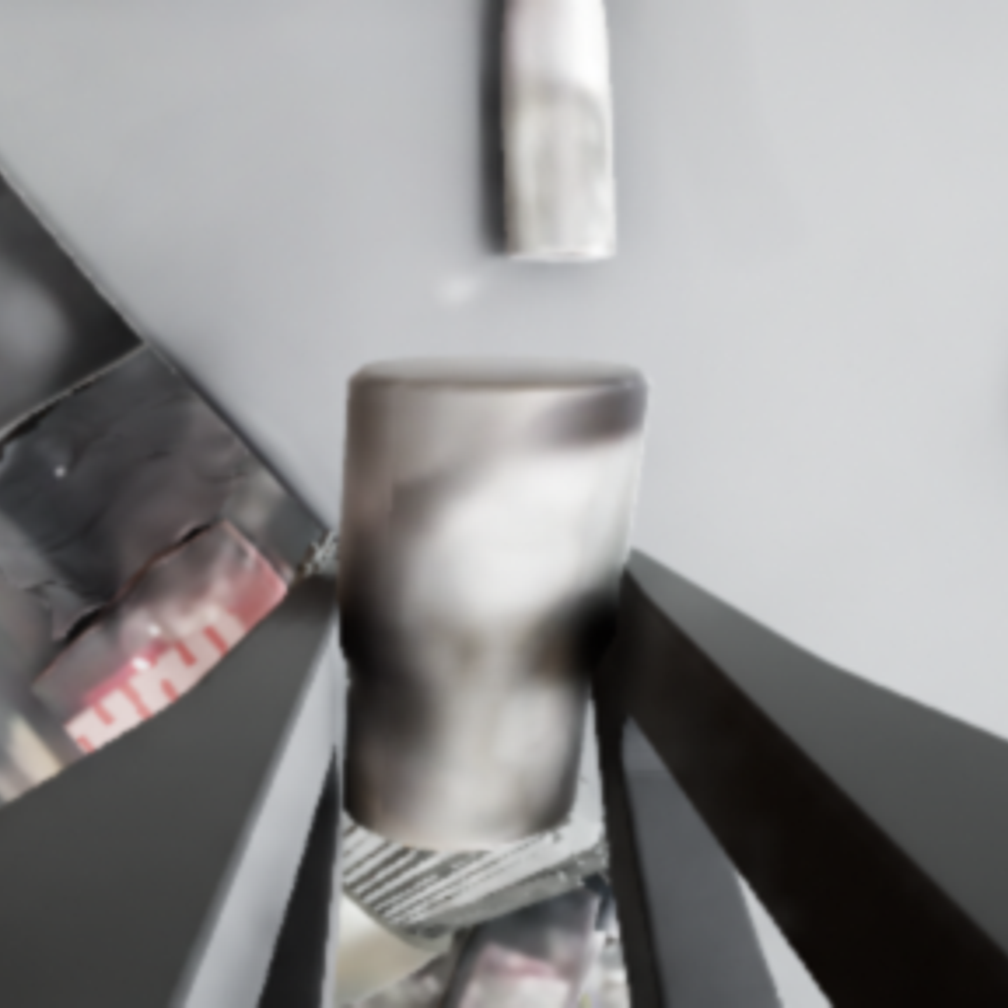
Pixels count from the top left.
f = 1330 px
1. If I'm looking through this camera, how far away is the short metal cylinder seen at [467, 747]?
Its depth is about 3.8 inches.
2. Okay, and how long is the short metal cylinder seen at [467, 747]?
Roughly 1.4 inches.
3. How broad is the short metal cylinder seen at [467, 747]?
Around 0.8 inches, I'd say.
